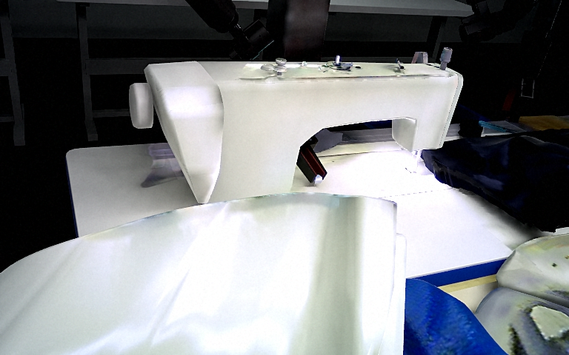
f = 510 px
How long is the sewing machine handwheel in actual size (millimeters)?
71 millimetres.
